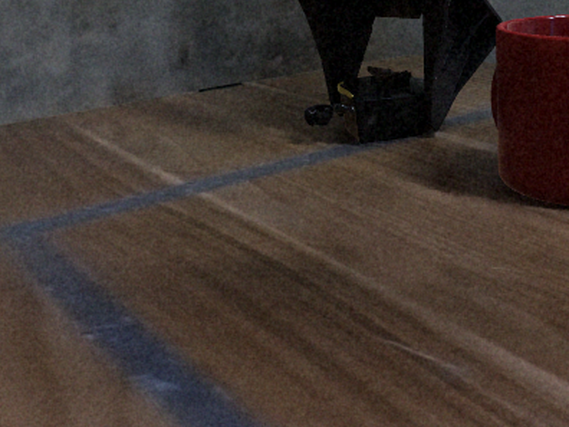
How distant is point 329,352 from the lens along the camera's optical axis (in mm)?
249

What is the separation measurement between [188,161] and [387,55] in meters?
0.38

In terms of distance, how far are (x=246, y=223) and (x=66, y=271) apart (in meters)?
0.08

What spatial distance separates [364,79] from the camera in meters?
0.51

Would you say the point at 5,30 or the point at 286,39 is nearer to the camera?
the point at 5,30

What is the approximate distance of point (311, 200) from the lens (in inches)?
15.08

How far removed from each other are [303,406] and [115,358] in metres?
0.07

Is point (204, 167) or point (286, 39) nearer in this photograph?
point (204, 167)

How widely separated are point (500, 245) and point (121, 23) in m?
0.40

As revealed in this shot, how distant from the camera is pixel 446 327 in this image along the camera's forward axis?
0.26m

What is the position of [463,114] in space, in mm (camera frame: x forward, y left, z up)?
(533, -127, 70)

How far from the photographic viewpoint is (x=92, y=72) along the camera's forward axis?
60.9 centimetres

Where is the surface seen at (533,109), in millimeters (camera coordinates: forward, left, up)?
(345, -115, 48)

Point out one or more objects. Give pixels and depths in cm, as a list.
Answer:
- black tape measure (403, 97): 46.4 cm
- red mug (568, 134): 33.8 cm

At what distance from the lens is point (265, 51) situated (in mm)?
692

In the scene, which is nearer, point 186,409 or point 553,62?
point 186,409

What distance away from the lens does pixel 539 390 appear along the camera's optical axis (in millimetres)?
223

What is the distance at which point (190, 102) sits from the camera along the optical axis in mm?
609
